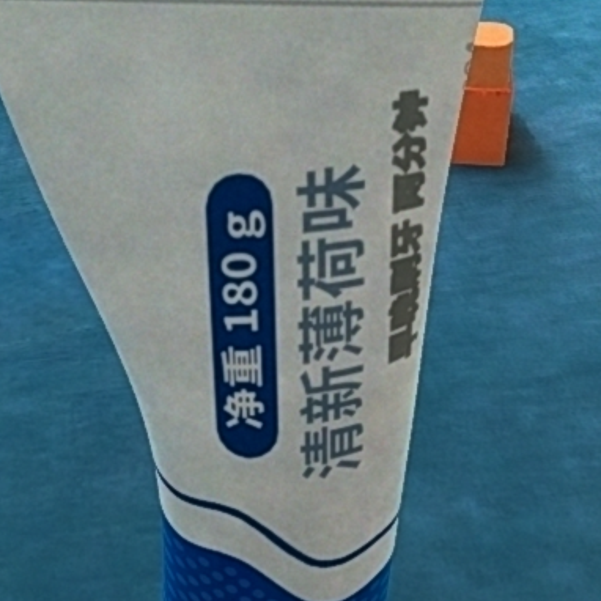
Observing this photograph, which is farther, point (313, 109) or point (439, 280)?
point (439, 280)

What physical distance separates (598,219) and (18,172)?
0.26 meters

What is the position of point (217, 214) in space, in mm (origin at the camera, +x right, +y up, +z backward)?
(-10, 10, -126)

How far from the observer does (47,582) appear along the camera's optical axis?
11.85 inches

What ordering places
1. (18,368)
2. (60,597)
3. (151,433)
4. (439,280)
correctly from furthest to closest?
(439,280)
(18,368)
(60,597)
(151,433)

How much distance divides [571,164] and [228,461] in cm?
38.7

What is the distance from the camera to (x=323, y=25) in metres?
0.12

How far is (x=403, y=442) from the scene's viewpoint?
0.489ft

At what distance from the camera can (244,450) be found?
0.459 feet

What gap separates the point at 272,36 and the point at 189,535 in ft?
0.23

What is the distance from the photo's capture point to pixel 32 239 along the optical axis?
1.458 feet

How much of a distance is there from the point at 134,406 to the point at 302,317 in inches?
9.34

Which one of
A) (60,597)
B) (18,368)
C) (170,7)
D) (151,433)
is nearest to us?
(170,7)

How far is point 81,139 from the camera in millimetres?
122

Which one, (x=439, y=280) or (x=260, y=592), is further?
(x=439, y=280)

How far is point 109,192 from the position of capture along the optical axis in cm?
12.5

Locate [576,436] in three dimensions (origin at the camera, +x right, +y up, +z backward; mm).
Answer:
(89, -44, -350)

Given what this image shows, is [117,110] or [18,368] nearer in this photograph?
[117,110]

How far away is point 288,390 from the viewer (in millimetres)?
136

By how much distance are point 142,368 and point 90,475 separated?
0.21 meters

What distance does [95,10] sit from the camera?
11.6 cm

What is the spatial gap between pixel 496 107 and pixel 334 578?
1.172 feet

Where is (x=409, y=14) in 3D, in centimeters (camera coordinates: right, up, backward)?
(1.2, 3.3, -12.1)
